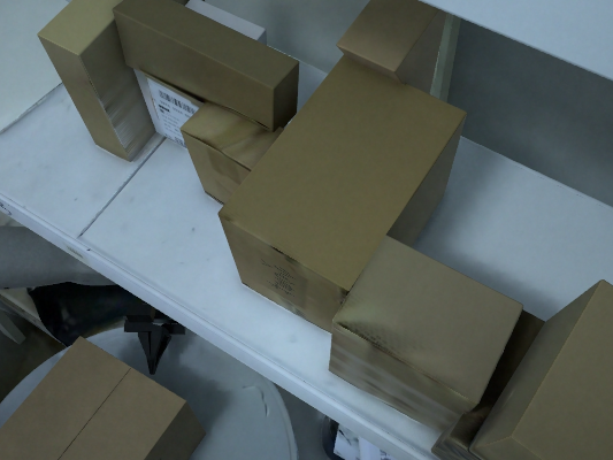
Kindly provide the distance between the spot at pixel (138, 299) and the large cardboard box at (286, 243). (in mm) Digits only.
Answer: 925
How far away does the long box at (178, 63) sit from the point where this was shot? (in mm) Digits only.
Answer: 731
How far does the large cardboard box at (286, 243) lie from the point of view of this shot? (in mm) Digits only.
Answer: 633
